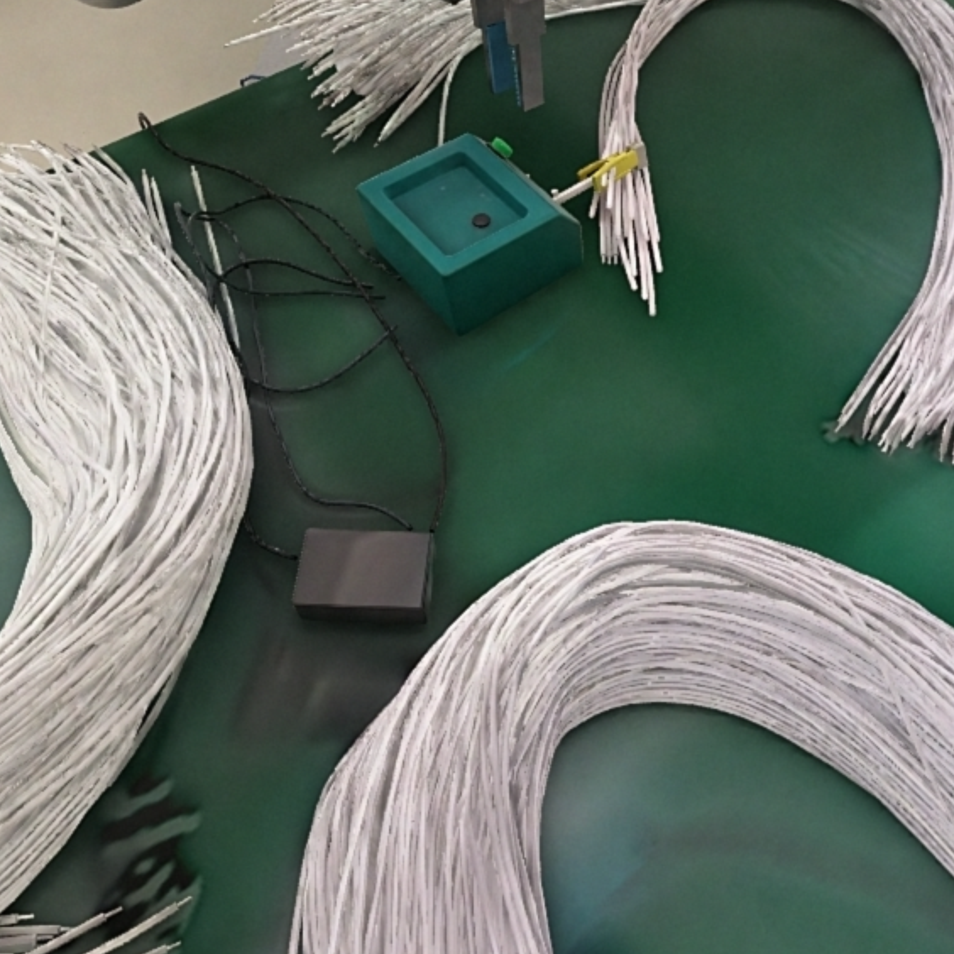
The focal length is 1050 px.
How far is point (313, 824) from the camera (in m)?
0.503
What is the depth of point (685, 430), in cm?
66.8
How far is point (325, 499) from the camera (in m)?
0.623
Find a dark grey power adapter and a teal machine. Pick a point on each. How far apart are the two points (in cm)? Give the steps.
Dark grey power adapter: at (340, 562), depth ≈ 57.8 cm
Teal machine: at (489, 249), depth ≈ 65.7 cm
Difference in the image plane ≈ 19.3 cm
Depth difference = 65.7 - 57.8 = 7.9 cm
Total distance = √(difference in the image plane² + depth difference²) = √(19.3² + 7.9²) = 20.9 cm
